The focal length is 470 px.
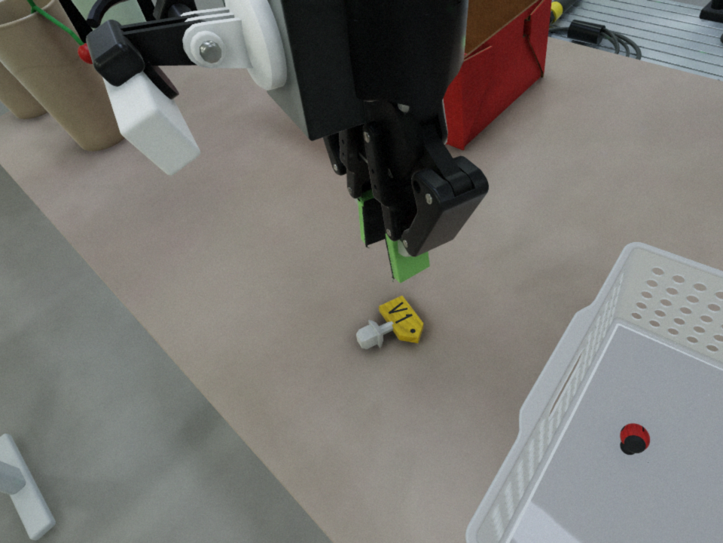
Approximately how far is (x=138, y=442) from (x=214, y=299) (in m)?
1.186

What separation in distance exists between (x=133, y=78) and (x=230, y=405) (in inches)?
10.19

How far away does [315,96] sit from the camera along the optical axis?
7.25 inches

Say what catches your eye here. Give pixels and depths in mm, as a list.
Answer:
- white plastic basket (716, 434): 274 mm
- yellow tag (408, 327): 361 mm

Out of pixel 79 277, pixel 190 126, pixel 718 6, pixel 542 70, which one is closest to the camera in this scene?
pixel 542 70

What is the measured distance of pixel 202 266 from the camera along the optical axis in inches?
18.17

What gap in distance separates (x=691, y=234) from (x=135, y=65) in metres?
0.411

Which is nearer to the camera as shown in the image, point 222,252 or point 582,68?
point 222,252

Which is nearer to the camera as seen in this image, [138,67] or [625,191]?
[138,67]

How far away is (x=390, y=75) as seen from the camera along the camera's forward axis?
18.3 centimetres

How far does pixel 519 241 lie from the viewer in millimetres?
403

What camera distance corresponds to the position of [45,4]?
1.839 ft

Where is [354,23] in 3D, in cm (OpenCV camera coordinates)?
(-0.2, -8.9, 17.0)

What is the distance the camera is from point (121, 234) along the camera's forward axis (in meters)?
0.514

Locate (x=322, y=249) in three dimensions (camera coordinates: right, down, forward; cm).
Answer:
(-3.5, -2.1, 44.4)

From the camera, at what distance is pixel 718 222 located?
1.221 ft

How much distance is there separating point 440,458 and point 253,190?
343mm

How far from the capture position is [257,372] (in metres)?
0.376
